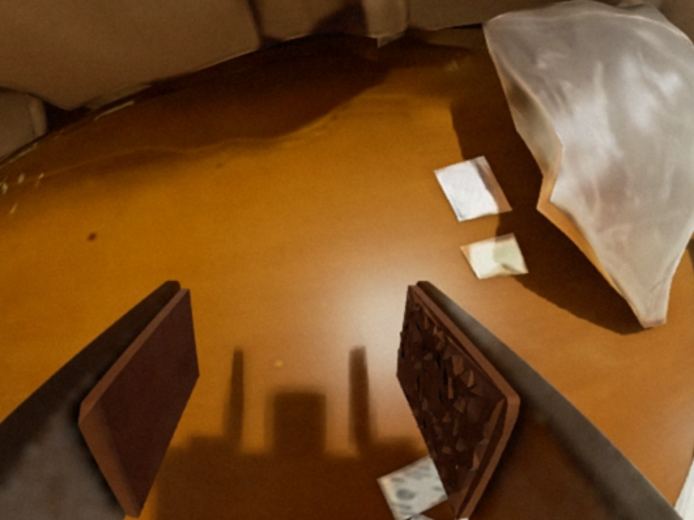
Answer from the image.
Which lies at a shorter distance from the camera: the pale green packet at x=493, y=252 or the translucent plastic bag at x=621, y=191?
the translucent plastic bag
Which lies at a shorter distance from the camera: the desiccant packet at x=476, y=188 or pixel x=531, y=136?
pixel x=531, y=136
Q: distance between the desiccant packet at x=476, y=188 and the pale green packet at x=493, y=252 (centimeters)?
approximately 3.9 centimeters
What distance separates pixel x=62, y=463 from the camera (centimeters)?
approximately 2.7 centimeters
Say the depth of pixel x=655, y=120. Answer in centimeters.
approximately 11.2 centimeters
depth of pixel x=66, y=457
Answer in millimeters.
approximately 28 millimeters
